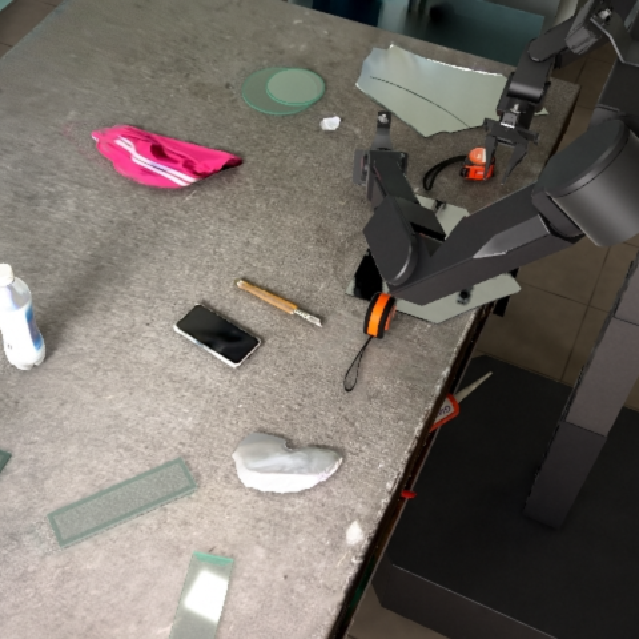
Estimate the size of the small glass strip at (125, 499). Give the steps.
Real span ≈ 22.3 cm
Endpoints: (53, 531), (190, 472)
Apparent span = √((190 − 53)² + (531 − 472)²) = 149 px
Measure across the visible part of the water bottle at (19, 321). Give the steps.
Real span ≈ 5.6 cm
Endpoints: (0, 328), (34, 317)
Apparent span = √((34 − 0)² + (328 − 317)²) = 36 px
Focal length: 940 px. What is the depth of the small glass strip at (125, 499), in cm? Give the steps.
Depth = focal length × real span / apparent span = 940 × 22.3 / 149 = 140.7 cm
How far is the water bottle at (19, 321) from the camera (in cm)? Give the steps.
Depth = focal length × real span / apparent span = 940 × 5.6 / 36 = 146.2 cm
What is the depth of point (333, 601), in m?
1.339
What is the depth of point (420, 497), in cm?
201.4
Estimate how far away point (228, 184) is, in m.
1.899
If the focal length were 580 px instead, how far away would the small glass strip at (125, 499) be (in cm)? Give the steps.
Depth = focal length × real span / apparent span = 580 × 22.3 / 149 = 86.8 cm
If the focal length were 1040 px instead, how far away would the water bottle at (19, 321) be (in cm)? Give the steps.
Depth = focal length × real span / apparent span = 1040 × 5.6 / 36 = 161.8 cm
